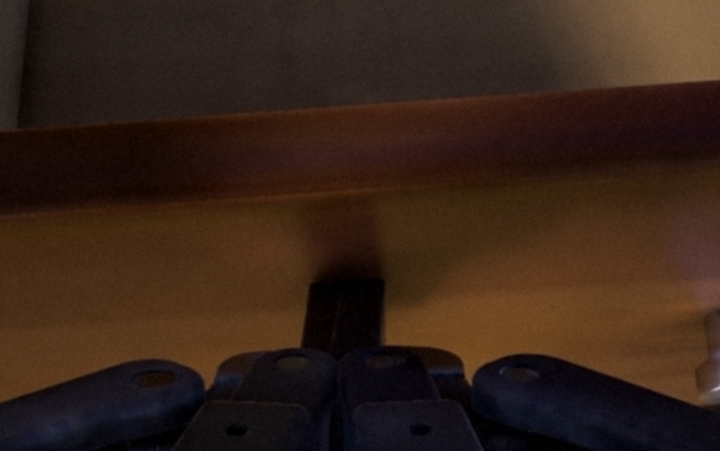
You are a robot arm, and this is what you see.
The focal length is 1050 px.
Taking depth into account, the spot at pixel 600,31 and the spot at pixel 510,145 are 14.6 cm apart.
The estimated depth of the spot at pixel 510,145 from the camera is 15.3 cm.
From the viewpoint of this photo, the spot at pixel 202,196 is 15.1 cm away.
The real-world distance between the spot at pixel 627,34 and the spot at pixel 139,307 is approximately 16.6 cm.
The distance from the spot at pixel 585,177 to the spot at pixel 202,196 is 5.6 cm.
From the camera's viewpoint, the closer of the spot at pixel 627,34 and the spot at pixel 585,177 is the spot at pixel 585,177.
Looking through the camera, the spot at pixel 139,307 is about 18.1 cm away.
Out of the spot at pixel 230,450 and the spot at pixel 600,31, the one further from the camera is the spot at pixel 600,31.
